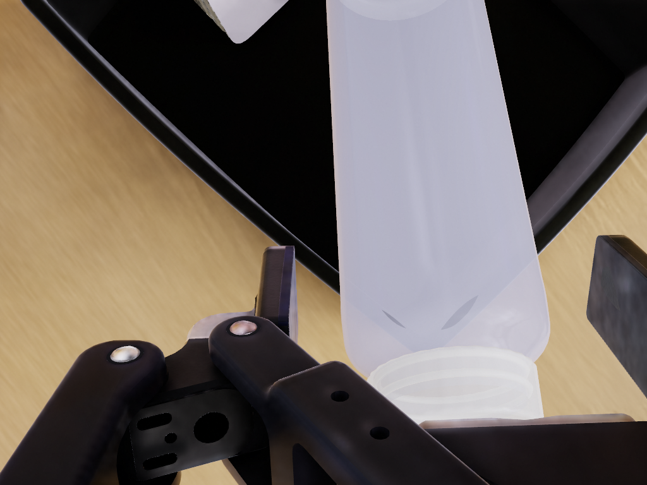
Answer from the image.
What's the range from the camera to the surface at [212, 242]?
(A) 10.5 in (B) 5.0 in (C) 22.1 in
(A)
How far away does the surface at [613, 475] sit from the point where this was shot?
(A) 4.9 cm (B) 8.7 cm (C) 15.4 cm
(B)
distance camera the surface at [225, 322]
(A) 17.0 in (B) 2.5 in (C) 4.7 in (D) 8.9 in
(C)
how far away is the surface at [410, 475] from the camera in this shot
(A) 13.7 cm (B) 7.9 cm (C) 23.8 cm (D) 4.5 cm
(B)
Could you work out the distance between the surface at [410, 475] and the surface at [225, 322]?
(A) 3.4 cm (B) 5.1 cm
(B)
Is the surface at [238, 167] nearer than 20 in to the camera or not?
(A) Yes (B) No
(A)
